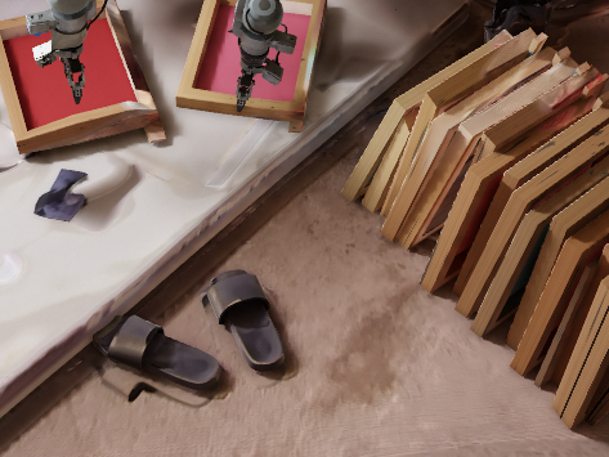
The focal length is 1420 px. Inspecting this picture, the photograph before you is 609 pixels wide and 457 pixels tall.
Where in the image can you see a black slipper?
(122, 334)

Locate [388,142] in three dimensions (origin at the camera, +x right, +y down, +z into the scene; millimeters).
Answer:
(183, -188, 3089)

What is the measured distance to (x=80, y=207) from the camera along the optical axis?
3202mm

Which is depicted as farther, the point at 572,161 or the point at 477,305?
the point at 477,305

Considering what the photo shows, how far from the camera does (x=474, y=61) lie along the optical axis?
3.070 metres

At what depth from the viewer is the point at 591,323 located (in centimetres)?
270.4

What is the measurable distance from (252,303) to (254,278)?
5.4 centimetres

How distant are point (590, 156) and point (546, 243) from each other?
0.206 m

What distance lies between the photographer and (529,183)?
274.5 centimetres

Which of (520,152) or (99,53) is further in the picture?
(99,53)

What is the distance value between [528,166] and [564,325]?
32.6cm

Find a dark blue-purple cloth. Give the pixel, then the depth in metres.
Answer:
(63,210), 3.193 metres

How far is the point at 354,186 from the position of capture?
3.277 m

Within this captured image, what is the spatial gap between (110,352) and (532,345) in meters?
0.880

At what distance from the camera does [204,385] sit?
2.955 m

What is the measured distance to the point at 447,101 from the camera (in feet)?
9.415

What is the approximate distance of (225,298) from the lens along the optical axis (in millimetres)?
3058

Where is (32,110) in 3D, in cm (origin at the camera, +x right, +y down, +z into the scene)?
(-64.7, -28.3, 338.5)
